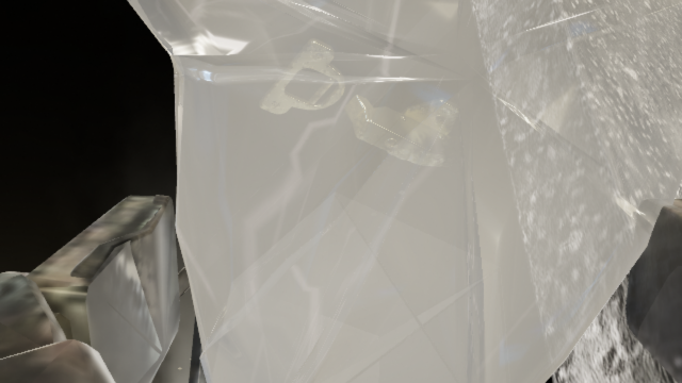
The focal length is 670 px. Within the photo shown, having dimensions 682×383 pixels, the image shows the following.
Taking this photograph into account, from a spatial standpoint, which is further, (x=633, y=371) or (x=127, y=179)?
(x=127, y=179)

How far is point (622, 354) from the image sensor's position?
0.526 ft

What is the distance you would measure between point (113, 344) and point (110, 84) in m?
0.308

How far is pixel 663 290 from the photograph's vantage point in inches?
3.74

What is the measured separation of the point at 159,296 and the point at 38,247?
450mm

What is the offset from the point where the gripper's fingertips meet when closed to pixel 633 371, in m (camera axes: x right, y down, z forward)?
(0.059, 0.034, 0.044)

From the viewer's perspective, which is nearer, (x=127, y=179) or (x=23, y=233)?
(x=127, y=179)

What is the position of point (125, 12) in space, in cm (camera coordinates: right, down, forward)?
(-10.3, -8.6, 31.8)

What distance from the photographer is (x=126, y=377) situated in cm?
7.9

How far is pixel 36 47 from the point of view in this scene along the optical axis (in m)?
0.334

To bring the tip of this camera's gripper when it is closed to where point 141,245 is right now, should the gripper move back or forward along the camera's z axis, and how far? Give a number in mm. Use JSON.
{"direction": "back", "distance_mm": 30}

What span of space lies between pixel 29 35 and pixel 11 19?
0.037 feet

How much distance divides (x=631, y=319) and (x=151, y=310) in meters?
0.073

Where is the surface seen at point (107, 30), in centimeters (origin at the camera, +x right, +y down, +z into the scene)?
(-11.5, -7.9, 32.7)

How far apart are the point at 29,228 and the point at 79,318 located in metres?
0.449

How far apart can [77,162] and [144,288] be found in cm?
35.4

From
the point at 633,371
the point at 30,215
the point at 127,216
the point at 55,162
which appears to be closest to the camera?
the point at 127,216

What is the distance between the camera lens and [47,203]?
44.8 centimetres

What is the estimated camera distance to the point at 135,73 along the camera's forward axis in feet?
1.153

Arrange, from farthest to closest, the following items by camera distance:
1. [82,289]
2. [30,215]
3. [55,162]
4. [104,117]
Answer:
[30,215], [55,162], [104,117], [82,289]

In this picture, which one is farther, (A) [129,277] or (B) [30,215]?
(B) [30,215]

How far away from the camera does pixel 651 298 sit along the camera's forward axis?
98mm

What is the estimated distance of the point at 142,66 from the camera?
347 millimetres

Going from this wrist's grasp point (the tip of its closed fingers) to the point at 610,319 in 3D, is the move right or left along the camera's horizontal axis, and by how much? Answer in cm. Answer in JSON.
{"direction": "right", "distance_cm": 5.7}

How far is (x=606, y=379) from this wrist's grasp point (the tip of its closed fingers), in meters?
0.082

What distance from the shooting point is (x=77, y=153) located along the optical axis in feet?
1.328

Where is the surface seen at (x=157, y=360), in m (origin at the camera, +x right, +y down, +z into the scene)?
(-0.026, 0.024, 0.093)
